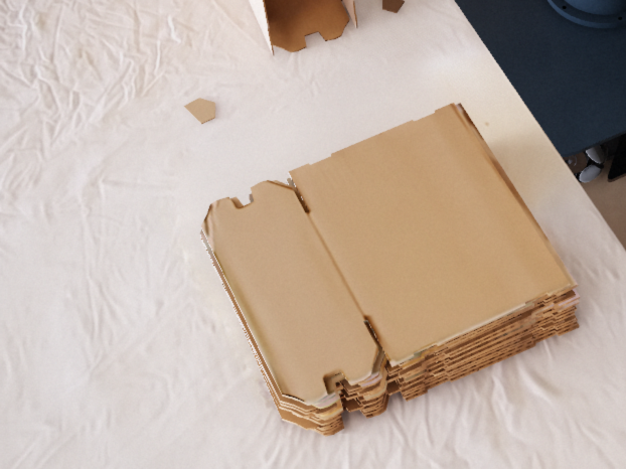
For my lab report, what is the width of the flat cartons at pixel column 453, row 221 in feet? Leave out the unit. 0.9
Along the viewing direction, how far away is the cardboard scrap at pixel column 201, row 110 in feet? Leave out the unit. 5.0
